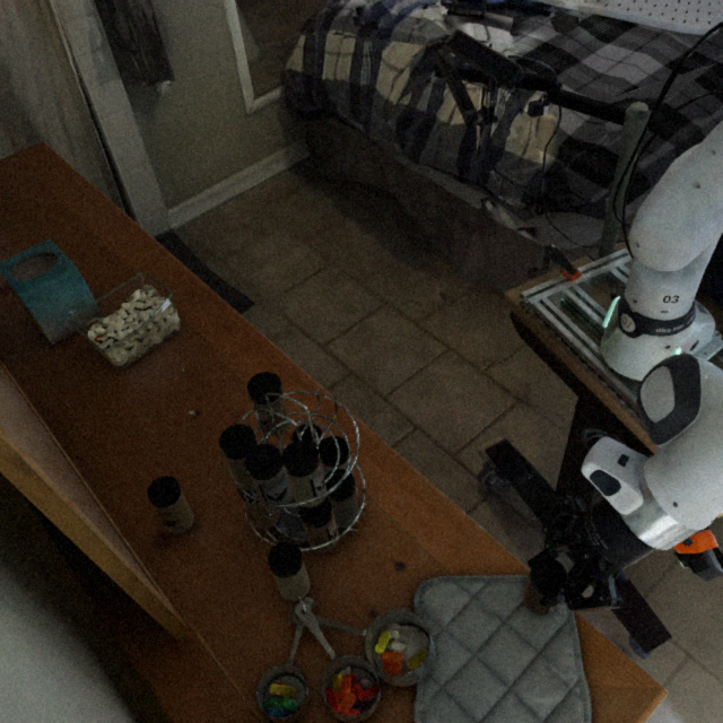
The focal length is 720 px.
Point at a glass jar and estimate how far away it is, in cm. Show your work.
Position in the image: (303, 486)
Edges: (291, 488), (324, 478)
Size in pixels = sqrt((324 - 291)^2 + (488 - 478)^2) = 34 px
Physical size ≈ 4.2 cm
Distance = focal length * physical size / size in pixels = 720 * 4.2 / 34 = 88.9 cm
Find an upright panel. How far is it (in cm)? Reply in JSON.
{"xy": [78, 511], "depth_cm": 73.4}
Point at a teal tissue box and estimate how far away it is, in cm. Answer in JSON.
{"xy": [38, 267], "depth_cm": 137.0}
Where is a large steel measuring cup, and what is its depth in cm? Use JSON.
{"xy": [420, 639], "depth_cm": 93.2}
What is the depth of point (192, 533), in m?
1.07
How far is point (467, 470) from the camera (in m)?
2.11
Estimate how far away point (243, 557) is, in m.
1.04
